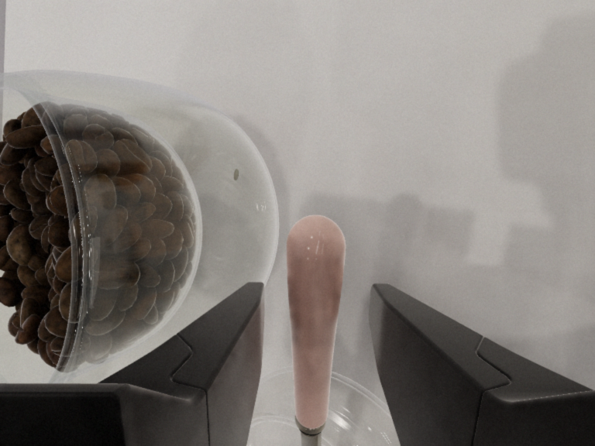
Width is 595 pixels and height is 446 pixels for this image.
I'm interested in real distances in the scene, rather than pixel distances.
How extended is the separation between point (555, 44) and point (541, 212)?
0.040 meters

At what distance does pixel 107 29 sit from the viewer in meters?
0.223

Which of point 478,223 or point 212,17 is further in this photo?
point 212,17

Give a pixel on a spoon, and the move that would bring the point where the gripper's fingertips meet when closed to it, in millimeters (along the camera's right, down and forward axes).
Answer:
[306, 265], offset (-3, -12, -21)

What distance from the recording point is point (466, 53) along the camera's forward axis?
0.119 metres

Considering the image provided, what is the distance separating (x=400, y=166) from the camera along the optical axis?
132 millimetres

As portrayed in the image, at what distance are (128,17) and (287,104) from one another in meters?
0.110

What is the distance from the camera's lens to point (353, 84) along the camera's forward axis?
14.0cm

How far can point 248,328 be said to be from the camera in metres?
0.081

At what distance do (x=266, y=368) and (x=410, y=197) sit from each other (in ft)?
0.292

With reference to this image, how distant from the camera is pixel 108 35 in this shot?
22.3 centimetres

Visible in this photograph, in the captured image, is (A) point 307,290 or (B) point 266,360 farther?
(B) point 266,360

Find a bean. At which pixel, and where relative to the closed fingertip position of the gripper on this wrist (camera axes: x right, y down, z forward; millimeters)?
(23, 251), offset (-85, -12, 20)

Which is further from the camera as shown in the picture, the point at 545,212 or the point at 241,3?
the point at 241,3

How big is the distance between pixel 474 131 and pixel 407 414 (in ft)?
0.248

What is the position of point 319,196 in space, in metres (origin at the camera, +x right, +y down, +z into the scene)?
(0.008, -0.009, 0.151)

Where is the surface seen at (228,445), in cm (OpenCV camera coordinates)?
(-1.1, 3.5, 7.0)

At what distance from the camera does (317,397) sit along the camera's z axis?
0.109 m

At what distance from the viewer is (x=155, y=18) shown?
19.9 cm
